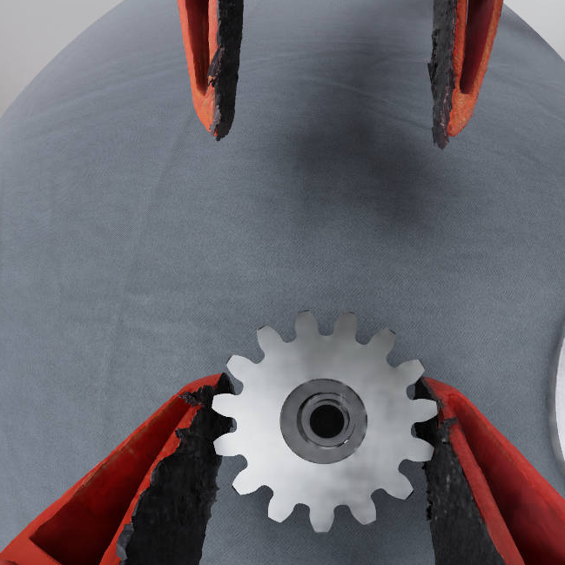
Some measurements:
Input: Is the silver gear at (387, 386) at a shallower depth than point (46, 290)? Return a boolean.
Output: True
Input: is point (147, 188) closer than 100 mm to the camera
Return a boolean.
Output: False
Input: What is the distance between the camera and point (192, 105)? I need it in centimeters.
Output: Approximately 23.6 cm
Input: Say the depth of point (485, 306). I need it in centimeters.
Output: Approximately 13.8 cm
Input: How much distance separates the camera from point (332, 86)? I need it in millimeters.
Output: Approximately 225 mm
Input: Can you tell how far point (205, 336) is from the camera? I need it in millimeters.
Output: Approximately 153 mm
